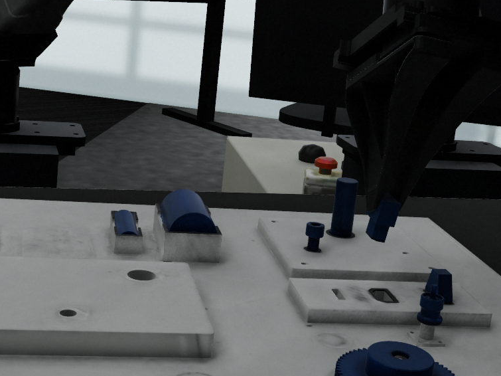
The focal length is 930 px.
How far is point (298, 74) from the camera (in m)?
1.934
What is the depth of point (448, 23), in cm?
50.7
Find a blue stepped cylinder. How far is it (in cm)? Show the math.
Position in the image: (432, 303)
Opposite edges: (428, 325), (433, 283)
Apparent span = sqrt((433 - 428)^2 + (325 - 283)^2) = 42 px
Real span: about 2.4 cm
Distance from the camera = focal length * real span / apparent span = 930 * 2.4 / 42 = 53.1 cm
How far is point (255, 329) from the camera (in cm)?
52.9
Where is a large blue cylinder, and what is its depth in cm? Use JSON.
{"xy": [192, 213], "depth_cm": 62.6}
